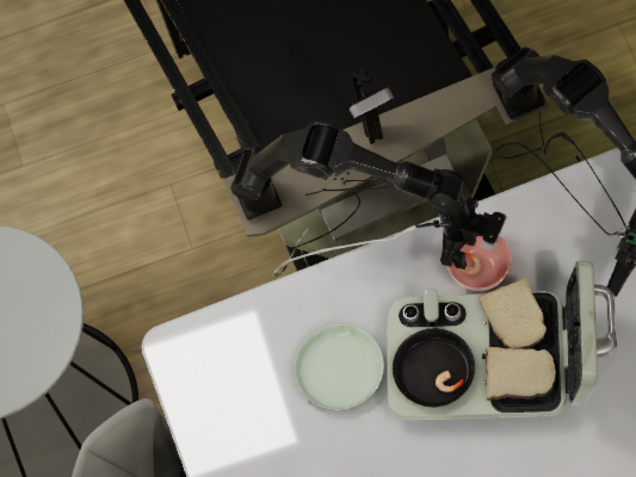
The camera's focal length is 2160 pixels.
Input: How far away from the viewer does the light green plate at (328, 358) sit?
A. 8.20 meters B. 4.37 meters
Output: B
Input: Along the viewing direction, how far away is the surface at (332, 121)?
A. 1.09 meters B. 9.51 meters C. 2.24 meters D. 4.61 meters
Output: D
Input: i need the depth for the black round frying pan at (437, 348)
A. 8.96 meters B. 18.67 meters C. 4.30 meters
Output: C
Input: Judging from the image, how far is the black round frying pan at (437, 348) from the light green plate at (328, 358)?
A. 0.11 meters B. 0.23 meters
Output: B
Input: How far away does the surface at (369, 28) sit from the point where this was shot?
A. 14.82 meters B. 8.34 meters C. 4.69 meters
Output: C
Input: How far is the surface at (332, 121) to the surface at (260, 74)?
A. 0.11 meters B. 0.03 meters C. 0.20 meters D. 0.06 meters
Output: C
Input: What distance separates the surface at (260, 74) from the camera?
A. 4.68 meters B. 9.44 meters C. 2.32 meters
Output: A
